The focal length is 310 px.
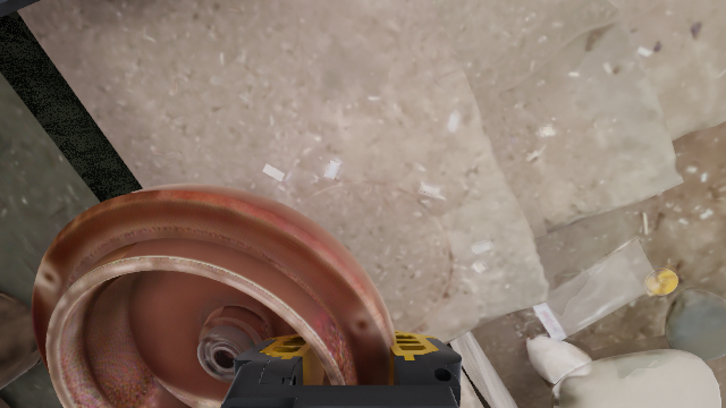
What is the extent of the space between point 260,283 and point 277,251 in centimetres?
1.4

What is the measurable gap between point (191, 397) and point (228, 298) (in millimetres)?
75

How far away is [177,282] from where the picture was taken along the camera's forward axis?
163mm

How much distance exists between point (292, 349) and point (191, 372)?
0.09 metres

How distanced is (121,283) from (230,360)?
0.07m

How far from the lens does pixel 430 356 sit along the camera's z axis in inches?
4.66

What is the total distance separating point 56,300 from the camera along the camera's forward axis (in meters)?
0.14

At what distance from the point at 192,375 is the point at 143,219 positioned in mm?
113

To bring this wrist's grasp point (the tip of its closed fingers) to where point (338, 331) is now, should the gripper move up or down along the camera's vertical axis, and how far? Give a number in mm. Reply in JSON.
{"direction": "up", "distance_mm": 26}

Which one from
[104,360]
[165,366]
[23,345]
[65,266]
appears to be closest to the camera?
[65,266]

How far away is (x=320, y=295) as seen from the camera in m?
0.13

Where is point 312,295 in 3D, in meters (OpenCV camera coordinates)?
(-0.020, 0.037, 0.126)

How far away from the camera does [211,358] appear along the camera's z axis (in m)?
0.16

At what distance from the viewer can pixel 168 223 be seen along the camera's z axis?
0.405 feet

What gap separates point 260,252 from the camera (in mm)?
123

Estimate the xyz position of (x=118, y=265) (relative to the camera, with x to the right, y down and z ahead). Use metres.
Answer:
(-0.092, 0.023, 0.117)

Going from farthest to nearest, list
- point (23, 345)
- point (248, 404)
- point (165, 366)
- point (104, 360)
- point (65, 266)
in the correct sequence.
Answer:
point (23, 345) → point (165, 366) → point (104, 360) → point (65, 266) → point (248, 404)

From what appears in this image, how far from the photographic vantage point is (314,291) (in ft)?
0.41

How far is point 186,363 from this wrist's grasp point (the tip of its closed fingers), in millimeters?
98

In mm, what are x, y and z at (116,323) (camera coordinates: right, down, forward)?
(-129, 63, 163)

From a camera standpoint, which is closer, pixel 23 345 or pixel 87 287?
pixel 87 287

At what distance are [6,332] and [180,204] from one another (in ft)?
0.96

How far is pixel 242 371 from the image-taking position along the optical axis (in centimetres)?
10.4

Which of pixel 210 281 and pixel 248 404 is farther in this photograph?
pixel 210 281

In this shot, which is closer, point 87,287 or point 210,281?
point 87,287

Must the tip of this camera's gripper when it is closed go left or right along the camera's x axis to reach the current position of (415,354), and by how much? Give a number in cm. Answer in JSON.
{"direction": "right", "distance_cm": 2.5}

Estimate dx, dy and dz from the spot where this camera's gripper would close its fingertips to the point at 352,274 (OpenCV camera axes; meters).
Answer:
(0.001, -0.051, -0.054)
